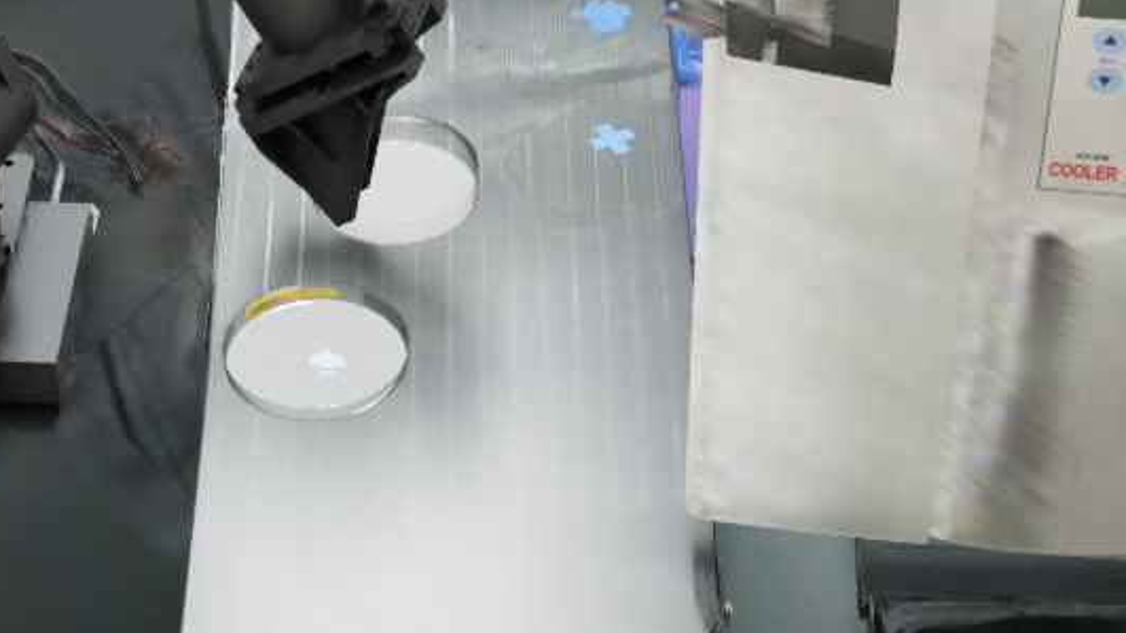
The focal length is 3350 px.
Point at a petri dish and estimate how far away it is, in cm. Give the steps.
Position in the image: (335, 369)
Opposite edges: (220, 351), (410, 351)
Size in the image = 410 - 220 = 190 px
True size: about 9.6 cm
Distance from the camera = focal length * true size / size in the image = 3350 * 9.6 / 190 = 169.3 cm
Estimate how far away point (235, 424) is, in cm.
166.7
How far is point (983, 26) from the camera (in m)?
1.347
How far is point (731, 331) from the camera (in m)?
1.482
